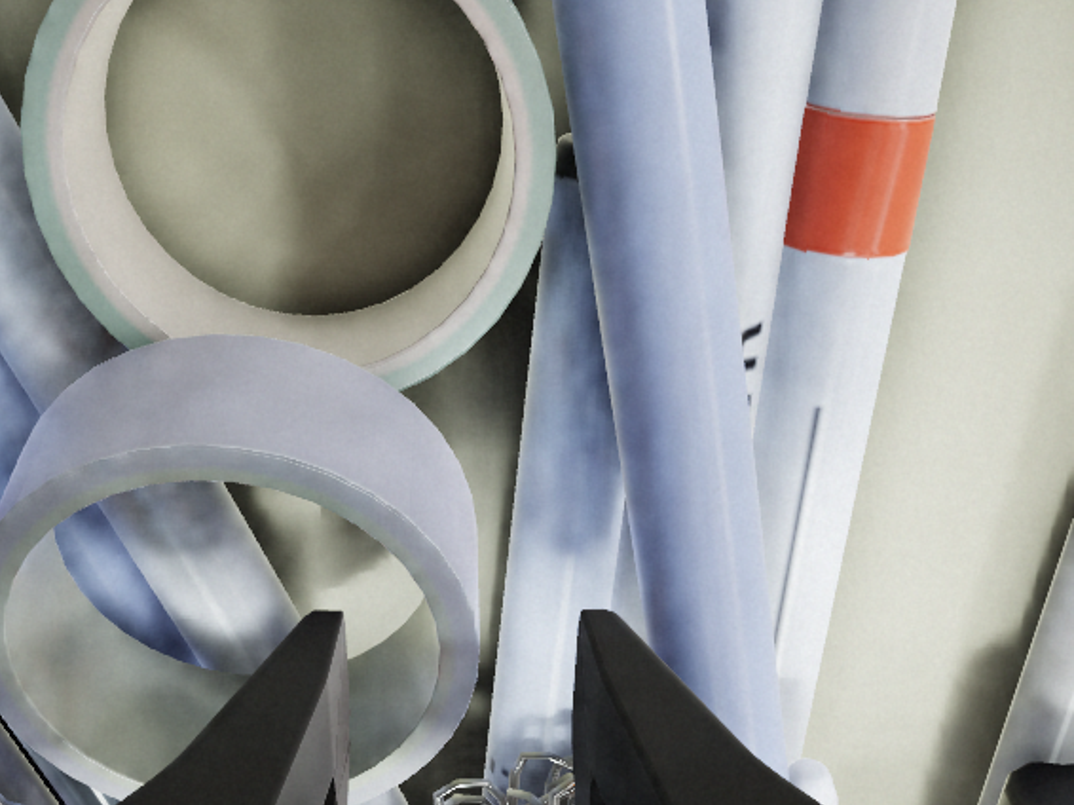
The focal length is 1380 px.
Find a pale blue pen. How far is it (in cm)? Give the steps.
Position in the image: (649, 56)
Opposite edges: (605, 360), (741, 345)
Span in pixels = √((741 − 605)² + (360 − 345)²) = 137 px
True span ≈ 1.1 cm
Distance from the camera = focal length × true span ÷ span in pixels = 1380 × 1.1 ÷ 137 = 11.1 cm
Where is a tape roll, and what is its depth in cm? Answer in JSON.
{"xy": [148, 280], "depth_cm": 12.3}
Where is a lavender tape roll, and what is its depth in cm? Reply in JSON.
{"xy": [145, 409], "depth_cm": 10.8}
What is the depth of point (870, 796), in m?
0.165
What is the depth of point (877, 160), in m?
0.118
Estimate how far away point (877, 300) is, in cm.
12.5
